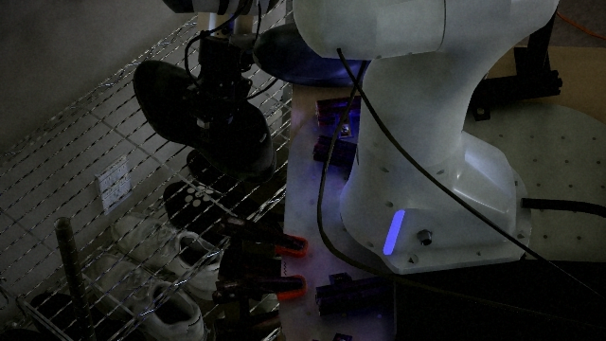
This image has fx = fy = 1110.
Is pixel (x=222, y=33) nearer than 0.7 metres to the camera or not?
Answer: no
Tell me the distance from the viewpoint to the wire rack located at (x=83, y=313).
Answer: 1.54 metres
I'm trying to figure out if pixel (x=71, y=84) or pixel (x=485, y=59) is closer to the camera. Which?
Answer: pixel (x=485, y=59)
I need to know which of pixel (x=403, y=219) and pixel (x=214, y=148) is farther from the camera.
Answer: pixel (x=214, y=148)
Please tell me the depth of pixel (x=181, y=48) as seen from the camera.
Answer: 2.20 metres
What is the depth value of pixel (x=258, y=251)?
Answer: 2.18 metres
distance pixel (x=222, y=33) and the wire rack located at (x=83, y=313)
Answer: 0.48 metres
